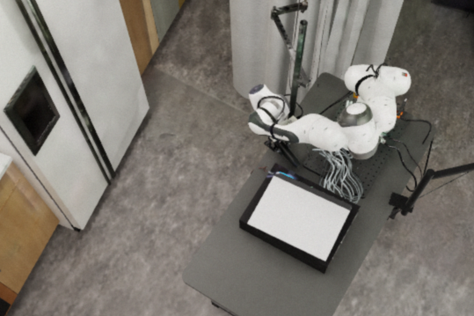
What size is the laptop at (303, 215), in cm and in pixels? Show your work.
Real size ≈ 34.0 cm
Endpoints: (262, 196), (339, 233)
Size in pixels = sqrt((339 - 262)^2 + (233 - 196)^2) = 85 px
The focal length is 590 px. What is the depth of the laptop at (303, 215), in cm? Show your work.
Depth = focal length * real size / size in pixels = 590 * 34.0 / 85 = 236.0 cm
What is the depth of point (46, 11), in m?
2.227
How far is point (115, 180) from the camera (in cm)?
350.4
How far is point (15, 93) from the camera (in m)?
2.214
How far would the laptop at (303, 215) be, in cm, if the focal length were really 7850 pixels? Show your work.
Depth = focal length * real size / size in pixels = 7850 * 34.0 / 85 = 3140.0 cm
